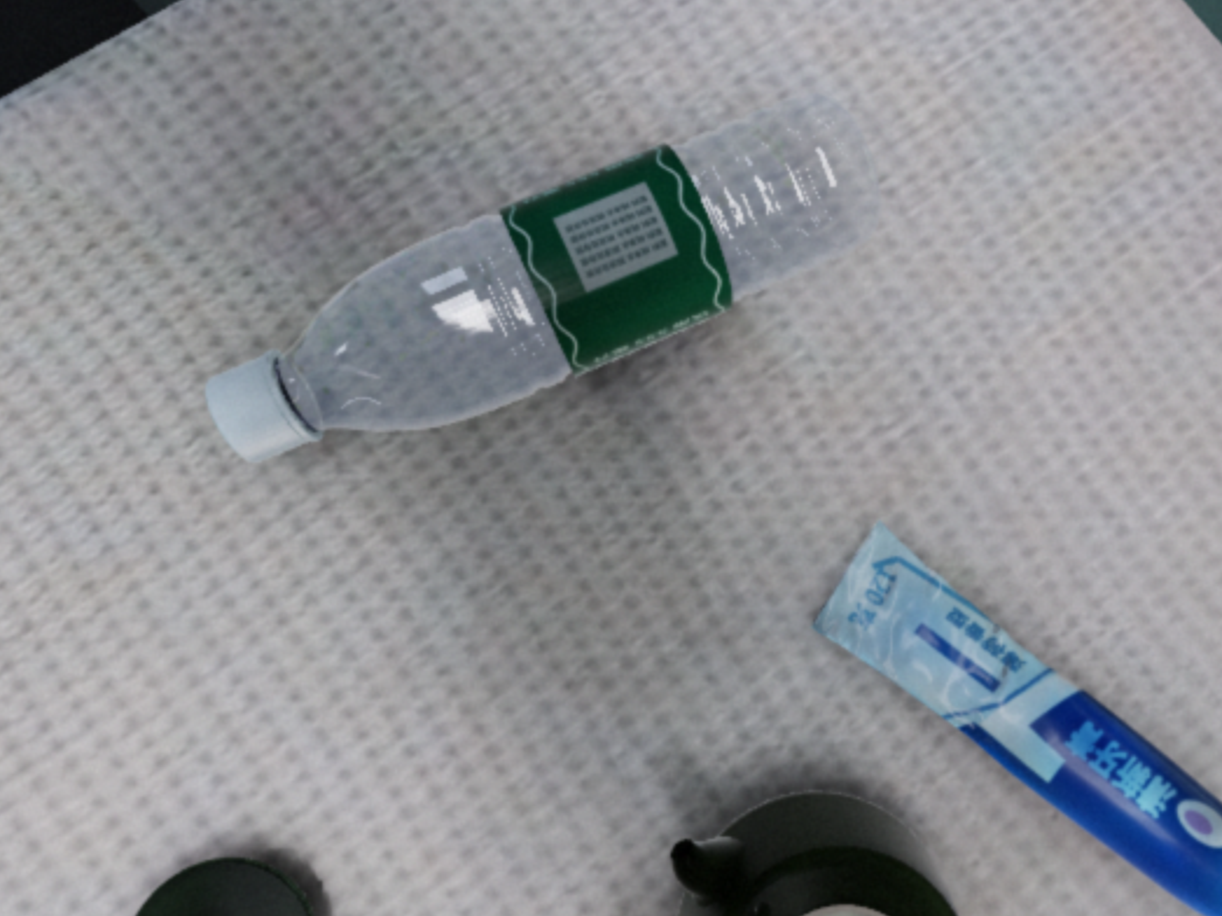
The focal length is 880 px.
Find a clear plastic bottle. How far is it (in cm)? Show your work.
Pixel: (435, 297)
Endpoints: (542, 189), (612, 359)
Apparent size = √((612 - 542)² + (359 - 189)²) = 184 px
Physical size ≈ 6.0 cm
Distance = focal length × physical size / apparent size = 880 × 6.0 / 184 = 28.7 cm
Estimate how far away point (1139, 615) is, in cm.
34.6
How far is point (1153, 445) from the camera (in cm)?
35.6
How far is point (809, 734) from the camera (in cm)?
32.8
